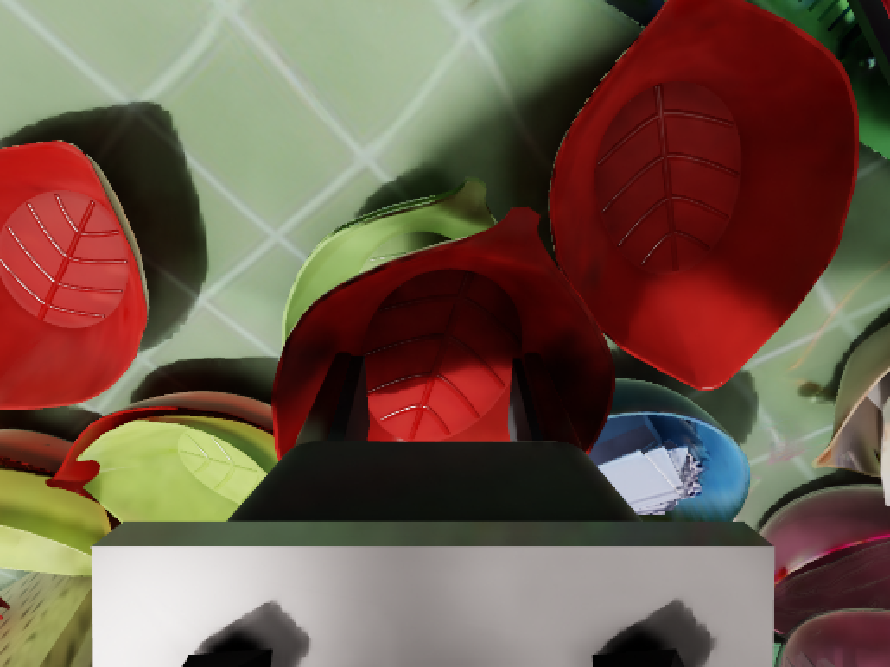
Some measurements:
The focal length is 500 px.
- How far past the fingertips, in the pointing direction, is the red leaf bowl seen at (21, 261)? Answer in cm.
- Estimated 5.5 cm.
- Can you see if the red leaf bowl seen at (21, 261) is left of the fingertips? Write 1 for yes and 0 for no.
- 1
